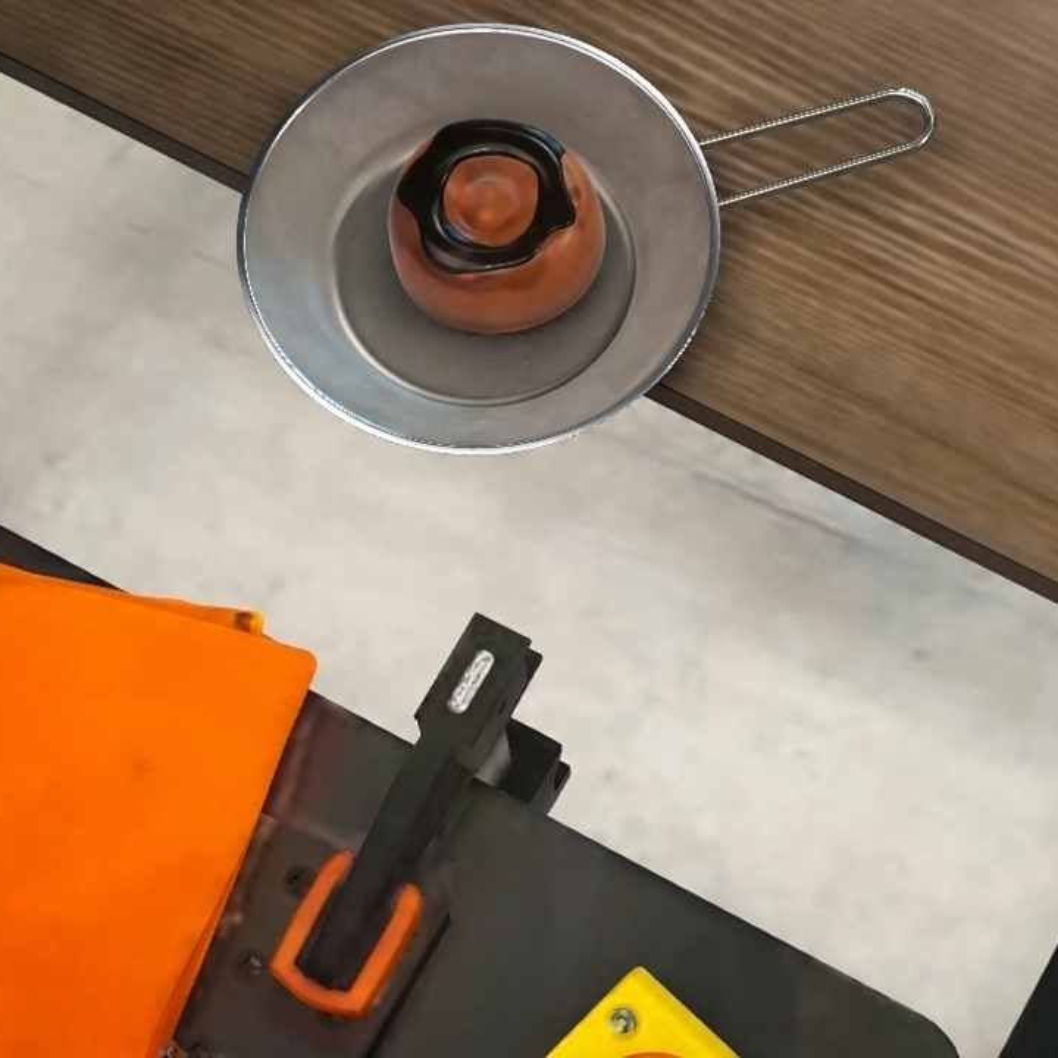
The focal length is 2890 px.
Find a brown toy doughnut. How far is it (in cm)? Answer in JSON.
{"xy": [484, 237], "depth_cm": 81.8}
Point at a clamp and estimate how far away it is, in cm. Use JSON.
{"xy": [360, 923], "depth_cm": 73.2}
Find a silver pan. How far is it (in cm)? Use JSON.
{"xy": [346, 271], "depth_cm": 84.0}
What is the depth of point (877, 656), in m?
1.55
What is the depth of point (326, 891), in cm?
74.5
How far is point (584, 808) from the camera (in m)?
1.51
